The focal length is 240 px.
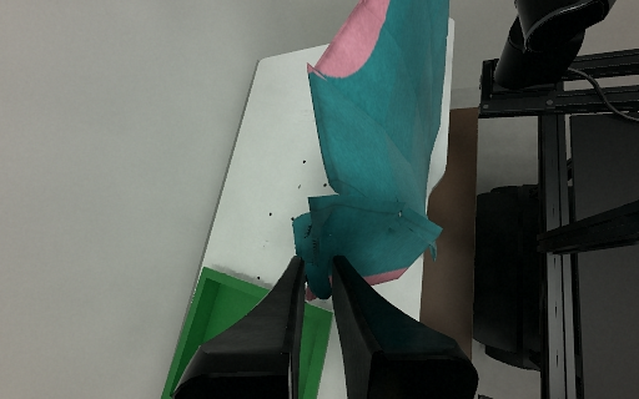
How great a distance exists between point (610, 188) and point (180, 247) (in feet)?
2.91

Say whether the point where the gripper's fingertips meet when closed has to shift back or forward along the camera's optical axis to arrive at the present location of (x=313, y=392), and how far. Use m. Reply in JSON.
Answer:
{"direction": "forward", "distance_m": 0.298}

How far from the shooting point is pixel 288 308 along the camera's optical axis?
0.243 feet

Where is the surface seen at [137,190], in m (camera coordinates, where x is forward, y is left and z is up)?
(0.528, 0.404, 0.021)

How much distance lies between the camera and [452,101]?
129.2 cm

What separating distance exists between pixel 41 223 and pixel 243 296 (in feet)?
1.29

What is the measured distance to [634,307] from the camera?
0.34 meters

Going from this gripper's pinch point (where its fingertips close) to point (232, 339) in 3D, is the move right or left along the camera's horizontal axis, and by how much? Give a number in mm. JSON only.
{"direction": "left", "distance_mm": 21}

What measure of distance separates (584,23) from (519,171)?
976mm

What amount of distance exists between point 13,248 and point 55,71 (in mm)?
297

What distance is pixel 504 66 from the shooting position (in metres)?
0.41

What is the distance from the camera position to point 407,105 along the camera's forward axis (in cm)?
22.5

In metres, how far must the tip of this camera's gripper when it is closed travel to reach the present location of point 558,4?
0.45

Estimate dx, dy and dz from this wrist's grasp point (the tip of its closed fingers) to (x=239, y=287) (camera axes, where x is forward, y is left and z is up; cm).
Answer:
(41.7, 18.3, -16.3)

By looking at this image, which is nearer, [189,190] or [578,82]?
[189,190]

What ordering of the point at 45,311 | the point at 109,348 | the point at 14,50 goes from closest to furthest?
the point at 14,50 < the point at 45,311 < the point at 109,348

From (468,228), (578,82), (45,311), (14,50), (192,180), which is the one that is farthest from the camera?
(578,82)

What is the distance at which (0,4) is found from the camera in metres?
0.35

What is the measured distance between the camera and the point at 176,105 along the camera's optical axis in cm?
59.4

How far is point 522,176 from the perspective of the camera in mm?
1073

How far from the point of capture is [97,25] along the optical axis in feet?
1.47

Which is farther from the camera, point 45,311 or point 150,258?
point 150,258

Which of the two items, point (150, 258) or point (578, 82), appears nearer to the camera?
point (150, 258)

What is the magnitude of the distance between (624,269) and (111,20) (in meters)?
0.98

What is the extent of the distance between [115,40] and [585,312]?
37.38 inches

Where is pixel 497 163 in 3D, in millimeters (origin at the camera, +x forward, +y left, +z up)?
(1125, -843, 169)

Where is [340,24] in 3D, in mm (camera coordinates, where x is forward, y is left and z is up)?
(1062, -92, 785)
